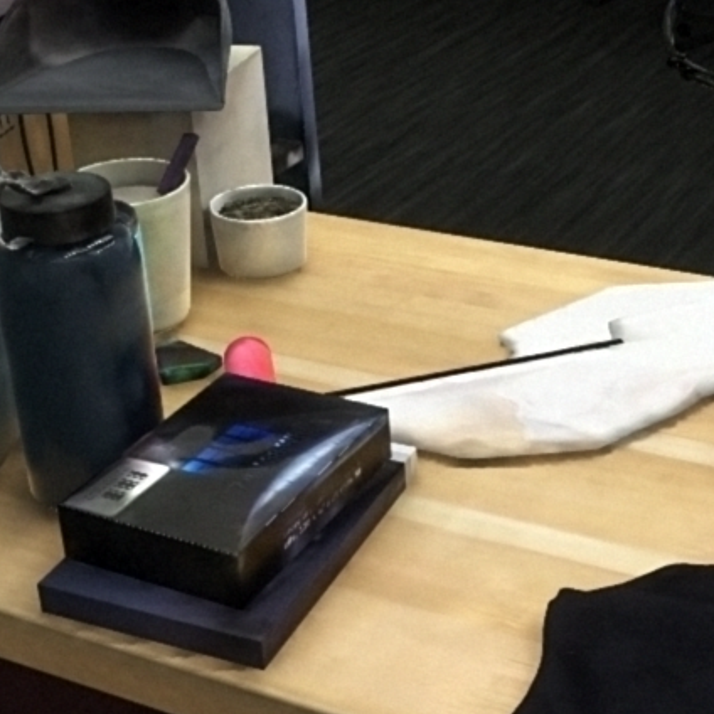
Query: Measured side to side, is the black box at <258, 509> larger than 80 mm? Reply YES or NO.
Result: YES
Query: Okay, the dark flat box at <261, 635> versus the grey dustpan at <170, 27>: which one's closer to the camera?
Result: the dark flat box
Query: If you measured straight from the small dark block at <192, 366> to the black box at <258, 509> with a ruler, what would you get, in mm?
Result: 285 mm
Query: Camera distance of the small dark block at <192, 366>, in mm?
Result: 1146 mm
